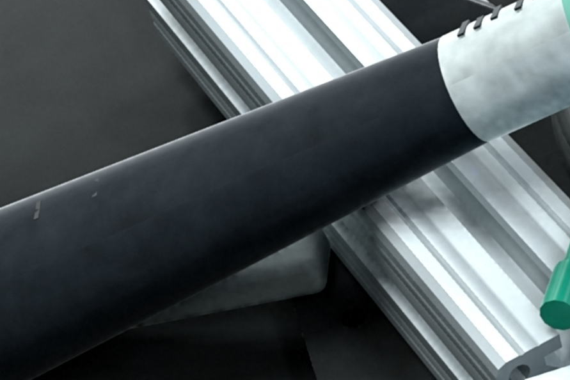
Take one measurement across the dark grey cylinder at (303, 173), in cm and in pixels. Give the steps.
Actual size ≈ 3.0 cm
Edges: (268, 103), (329, 224)
Size in the image = sqrt((329 - 268)^2 + (224 - 103)^2) = 136 px
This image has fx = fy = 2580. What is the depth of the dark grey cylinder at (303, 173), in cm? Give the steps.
Depth = focal length * actual size / size in the image = 2580 * 3.0 / 136 = 56.9 cm
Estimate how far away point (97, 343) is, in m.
0.597
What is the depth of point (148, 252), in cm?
57.5
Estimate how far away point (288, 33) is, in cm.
63.4
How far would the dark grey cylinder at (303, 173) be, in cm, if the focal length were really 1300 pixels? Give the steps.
Depth = focal length * actual size / size in the image = 1300 * 3.0 / 136 = 28.7 cm
